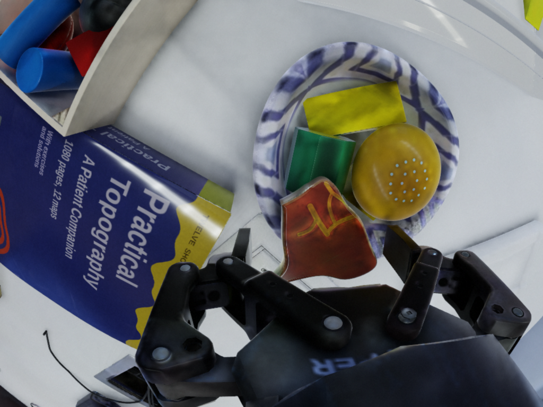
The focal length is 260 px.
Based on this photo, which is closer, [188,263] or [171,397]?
[171,397]

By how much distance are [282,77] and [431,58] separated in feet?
0.442

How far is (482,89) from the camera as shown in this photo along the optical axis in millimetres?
171

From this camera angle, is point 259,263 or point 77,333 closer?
point 259,263

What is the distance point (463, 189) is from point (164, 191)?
0.259 meters

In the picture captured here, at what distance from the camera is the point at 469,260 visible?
101 millimetres

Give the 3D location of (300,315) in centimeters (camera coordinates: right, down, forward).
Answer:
(0.9, 3.4, 7.3)

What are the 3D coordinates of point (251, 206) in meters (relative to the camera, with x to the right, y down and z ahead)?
(-0.016, 0.003, 0.205)

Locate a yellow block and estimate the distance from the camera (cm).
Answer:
[373,109], 15.2 cm

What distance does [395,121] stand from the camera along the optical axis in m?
0.149

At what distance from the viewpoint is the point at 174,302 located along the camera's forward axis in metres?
0.084

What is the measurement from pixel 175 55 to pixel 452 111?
0.228 metres

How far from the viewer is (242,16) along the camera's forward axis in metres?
0.150

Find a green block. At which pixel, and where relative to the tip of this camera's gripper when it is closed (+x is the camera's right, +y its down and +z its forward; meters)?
[322,159], offset (0.000, -0.045, -0.021)

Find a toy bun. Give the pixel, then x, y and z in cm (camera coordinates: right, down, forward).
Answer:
[408,161], at (8.3, -2.5, 14.2)

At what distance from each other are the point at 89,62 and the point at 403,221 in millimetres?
240

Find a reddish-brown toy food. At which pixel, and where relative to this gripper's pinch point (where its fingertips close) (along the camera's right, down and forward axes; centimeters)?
[330,243], offset (0.7, 0.6, -1.0)

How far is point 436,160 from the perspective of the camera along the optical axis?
0.478 feet

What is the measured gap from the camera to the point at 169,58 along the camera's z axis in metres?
0.158

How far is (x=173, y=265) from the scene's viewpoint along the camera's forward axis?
10.7cm

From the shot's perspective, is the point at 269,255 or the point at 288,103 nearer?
the point at 288,103
